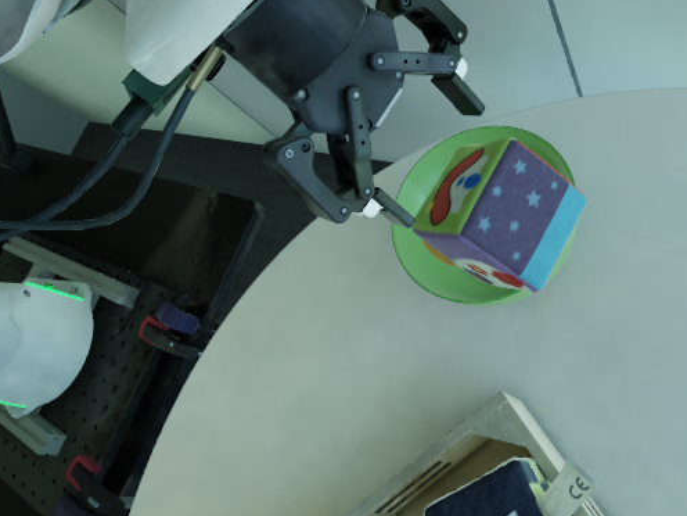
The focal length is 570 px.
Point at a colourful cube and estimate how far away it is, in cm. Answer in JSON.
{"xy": [470, 212], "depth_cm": 36.7}
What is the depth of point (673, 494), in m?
0.391
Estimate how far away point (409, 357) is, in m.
0.517
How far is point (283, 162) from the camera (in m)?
0.308
